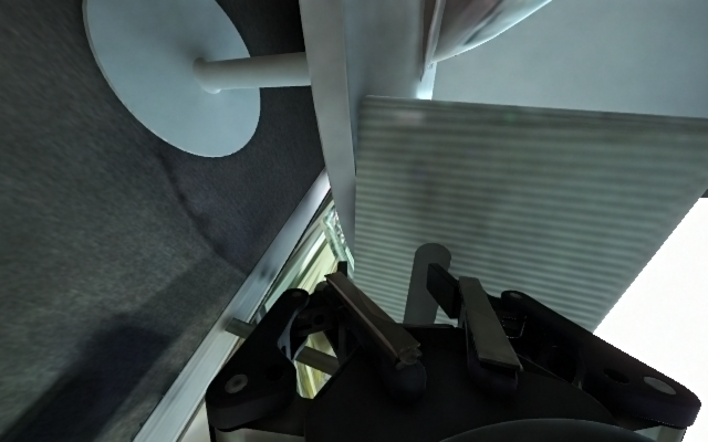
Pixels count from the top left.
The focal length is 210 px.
> Is point (x=115, y=358) farther from the camera than point (x=288, y=296), or is it the other way around?
My answer is point (x=115, y=358).
> depth from camera for point (x=188, y=95)
Somewhere near 0.664 m.
> Quick one: depth of point (x=21, y=220)?
Maybe 0.435 m.
> What's the straight distance from point (x=288, y=296) over to point (x=188, y=95)?
Estimated: 0.867 m.
> From where the camera sits, does point (x=99, y=341) lie nearer than point (x=470, y=115)?
No
> How far into the scene is point (x=218, y=146), counting from the camera?
Looks like 0.792 m.
> How far off is point (x=21, y=220) from point (x=115, y=358)?
Roughly 0.447 m.
> Distance, point (x=218, y=146) to point (x=99, y=341)?
Close to 0.683 m.
